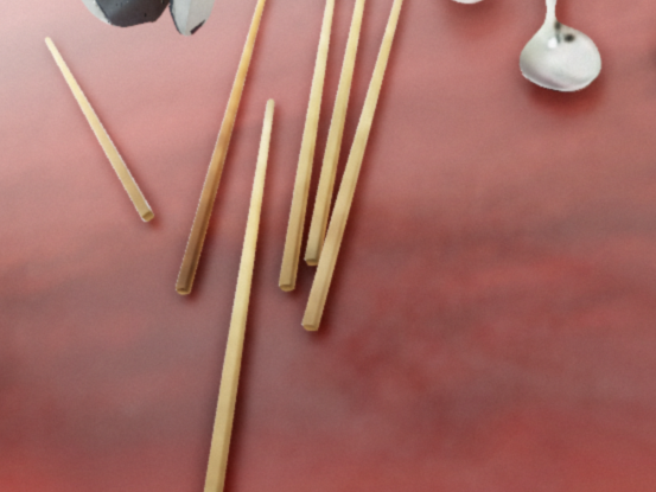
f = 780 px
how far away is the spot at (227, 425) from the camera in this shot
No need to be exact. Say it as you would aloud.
thirty-three centimetres
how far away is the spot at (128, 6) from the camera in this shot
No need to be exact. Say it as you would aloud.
thirty-six centimetres
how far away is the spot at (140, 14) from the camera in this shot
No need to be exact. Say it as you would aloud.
thirty-seven centimetres
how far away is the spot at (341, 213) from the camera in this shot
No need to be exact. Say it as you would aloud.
thirty-seven centimetres
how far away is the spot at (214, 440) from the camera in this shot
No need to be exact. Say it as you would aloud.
thirty-three centimetres
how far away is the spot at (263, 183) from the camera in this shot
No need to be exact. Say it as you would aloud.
forty-one centimetres
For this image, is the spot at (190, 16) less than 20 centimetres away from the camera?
no
